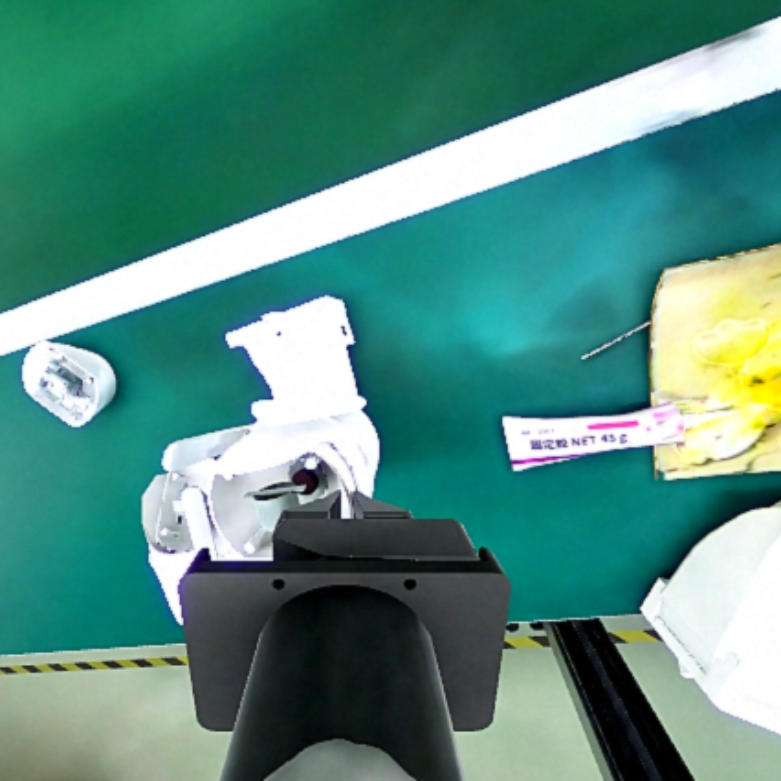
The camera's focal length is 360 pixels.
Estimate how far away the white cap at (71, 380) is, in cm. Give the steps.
Real size ~ 9.0 cm
Endpoints: (30, 350), (104, 405)
Size in pixels = sqrt((104 - 30)**2 + (405 - 350)**2) = 92 px
Distance = focal length * real size / size in pixels = 360 * 9.0 / 92 = 35.2 cm
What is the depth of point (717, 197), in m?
0.262
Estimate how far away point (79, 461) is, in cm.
43.3
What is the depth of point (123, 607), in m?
0.476
